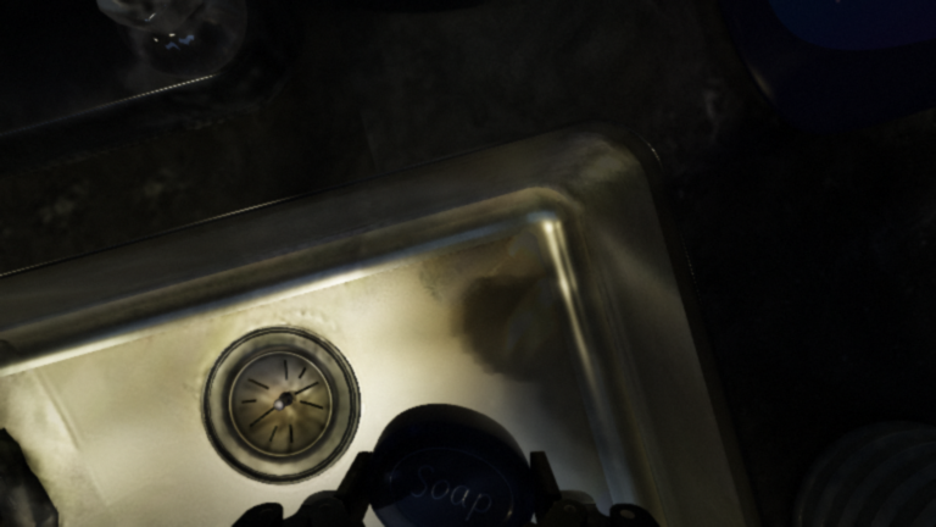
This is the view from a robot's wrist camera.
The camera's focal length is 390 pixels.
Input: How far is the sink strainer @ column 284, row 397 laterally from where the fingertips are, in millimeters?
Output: To line the gripper up with the sink strainer @ column 284, row 397, it needs to move 141 millimeters to the left.
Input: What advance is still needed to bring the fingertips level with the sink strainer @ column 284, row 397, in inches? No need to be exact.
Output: The axial distance from the jaws to the sink strainer @ column 284, row 397 is 5 inches.
